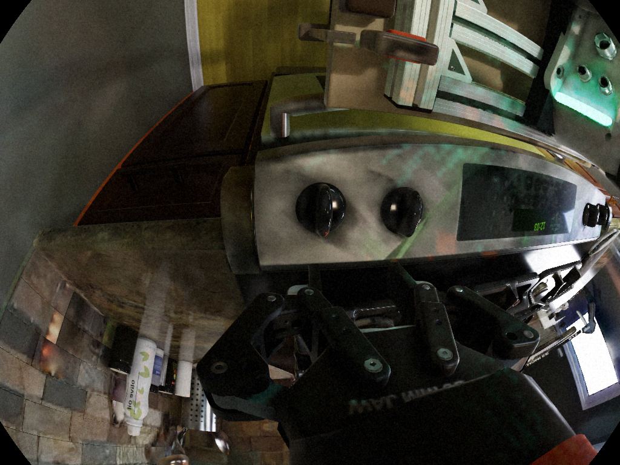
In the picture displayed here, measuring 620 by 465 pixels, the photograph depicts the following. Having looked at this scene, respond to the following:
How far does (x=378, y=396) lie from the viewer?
6.1 cm

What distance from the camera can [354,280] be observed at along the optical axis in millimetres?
275

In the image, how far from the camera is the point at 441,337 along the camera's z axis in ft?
0.251

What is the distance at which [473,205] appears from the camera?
0.240m

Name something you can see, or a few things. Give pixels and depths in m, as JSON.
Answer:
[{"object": "white shaker", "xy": [183, 371], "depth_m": 0.492}, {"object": "white bottle", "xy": [137, 392], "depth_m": 0.317}, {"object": "grate", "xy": [482, 290], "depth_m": 0.292}, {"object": "stove knob", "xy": [327, 207], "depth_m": 0.196}]

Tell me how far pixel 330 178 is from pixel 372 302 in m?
0.156

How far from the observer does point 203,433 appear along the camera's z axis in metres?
0.524

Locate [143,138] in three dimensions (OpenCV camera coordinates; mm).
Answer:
(-402, -227, 480)

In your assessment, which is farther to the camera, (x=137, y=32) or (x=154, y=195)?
(x=137, y=32)

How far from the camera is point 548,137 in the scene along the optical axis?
21.0cm

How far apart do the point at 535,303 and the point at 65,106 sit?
91.2cm

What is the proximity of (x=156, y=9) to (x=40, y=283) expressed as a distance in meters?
0.719

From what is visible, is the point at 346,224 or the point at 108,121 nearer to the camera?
the point at 346,224

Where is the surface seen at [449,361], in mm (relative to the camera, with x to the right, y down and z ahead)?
(45, 42, 65)

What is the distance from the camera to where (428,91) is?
0.599 ft

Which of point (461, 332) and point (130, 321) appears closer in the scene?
point (461, 332)

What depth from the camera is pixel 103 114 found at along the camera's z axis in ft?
1.096

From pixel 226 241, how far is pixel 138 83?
559mm
